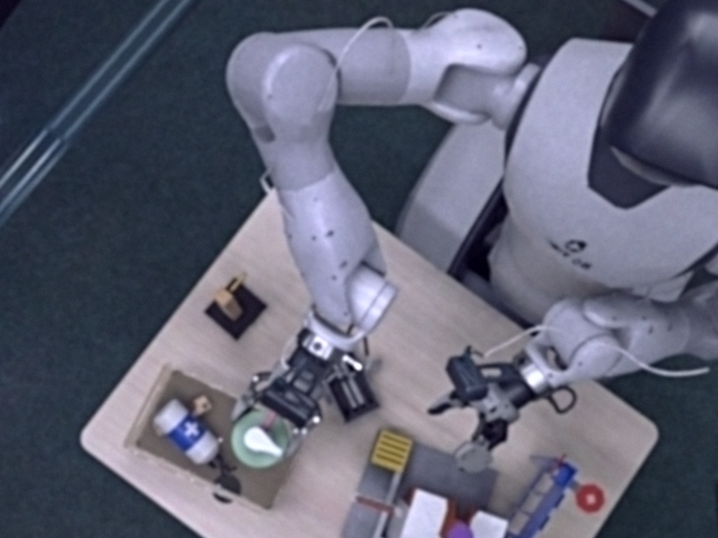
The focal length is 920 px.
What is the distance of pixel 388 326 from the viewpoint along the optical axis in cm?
158.2

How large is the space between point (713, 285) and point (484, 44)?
55.2 centimetres

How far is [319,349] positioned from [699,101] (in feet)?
1.988

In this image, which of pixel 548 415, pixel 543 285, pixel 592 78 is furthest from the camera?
pixel 548 415

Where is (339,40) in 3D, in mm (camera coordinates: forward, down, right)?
(1085, -268, -23)

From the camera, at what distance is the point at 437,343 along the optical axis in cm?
158.0

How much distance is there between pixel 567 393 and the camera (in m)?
1.572

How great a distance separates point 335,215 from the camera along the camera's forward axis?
3.749ft

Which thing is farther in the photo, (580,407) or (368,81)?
(580,407)

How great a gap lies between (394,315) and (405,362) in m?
0.084

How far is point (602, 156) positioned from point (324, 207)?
34.1cm

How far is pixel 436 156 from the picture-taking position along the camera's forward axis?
197.5 cm

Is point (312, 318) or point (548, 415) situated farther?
point (548, 415)

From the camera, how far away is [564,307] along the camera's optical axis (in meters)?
1.267

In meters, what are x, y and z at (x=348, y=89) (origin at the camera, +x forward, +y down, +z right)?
(1.098, -0.213, -0.013)

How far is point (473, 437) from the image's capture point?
1247 mm

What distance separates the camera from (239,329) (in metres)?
1.562
